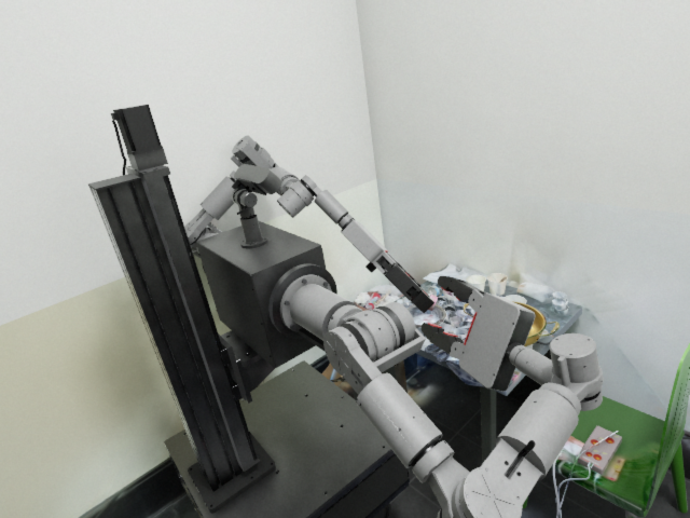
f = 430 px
Q1. Is the spot at (363,258) farther from the camera than the spot at (461,82), or is it the other way around?
A1. the spot at (363,258)

Q2. Is the spot at (421,278) farther from the camera than the spot at (1,275), or is it the other way around?
A2. the spot at (421,278)

Q3. Is the spot at (132,239) farther from the camera than the spot at (246,478), or is it the other way around?
A3. the spot at (246,478)

Q4. Now find how far the spot at (363,258) is from the spot at (461,82). Report lengths in centimeters. Don't use digits.
A4. eighty-six centimetres

Q5. What's the camera depth reading for the spot at (494,458) in centimeters? Don't use digits.
A5. fifty-eight centimetres

